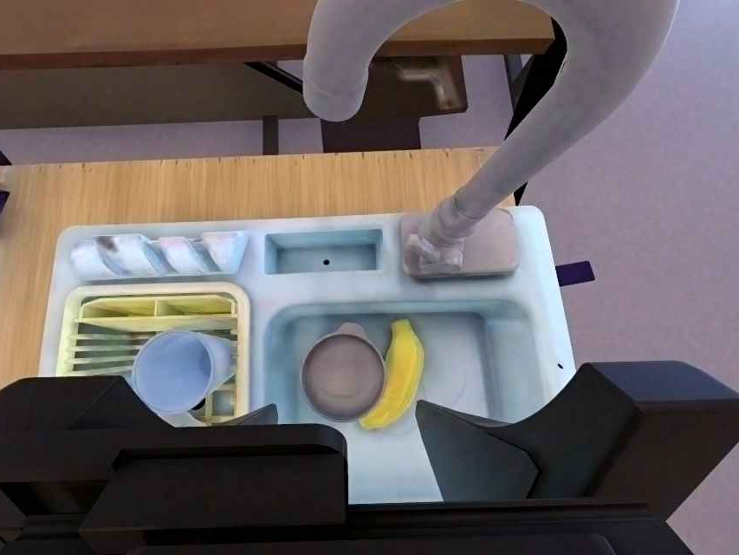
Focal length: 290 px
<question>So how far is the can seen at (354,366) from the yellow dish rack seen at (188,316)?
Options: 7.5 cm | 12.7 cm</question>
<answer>12.7 cm</answer>
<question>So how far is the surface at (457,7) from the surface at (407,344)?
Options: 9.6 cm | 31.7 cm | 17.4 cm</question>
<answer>31.7 cm</answer>
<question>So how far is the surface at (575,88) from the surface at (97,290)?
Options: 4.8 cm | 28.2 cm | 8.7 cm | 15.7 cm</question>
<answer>28.2 cm</answer>
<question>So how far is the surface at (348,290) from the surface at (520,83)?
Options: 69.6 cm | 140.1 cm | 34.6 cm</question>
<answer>140.1 cm</answer>
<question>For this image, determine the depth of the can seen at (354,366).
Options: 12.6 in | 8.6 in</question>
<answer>8.6 in</answer>
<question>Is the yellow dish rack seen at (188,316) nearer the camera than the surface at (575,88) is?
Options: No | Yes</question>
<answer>No</answer>
